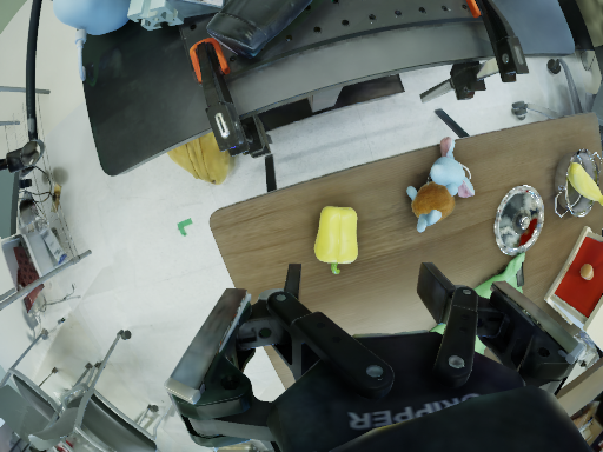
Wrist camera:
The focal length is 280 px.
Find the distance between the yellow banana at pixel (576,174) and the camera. It's about 9.3 inches away.
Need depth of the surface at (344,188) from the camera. It's roughly 11.6 inches from the lens.
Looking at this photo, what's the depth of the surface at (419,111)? The camera is 35.3 inches from the surface at (419,111).
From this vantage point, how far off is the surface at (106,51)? Estimated at 8.2 inches.
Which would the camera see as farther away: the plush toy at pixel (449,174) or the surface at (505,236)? The surface at (505,236) is more distant.
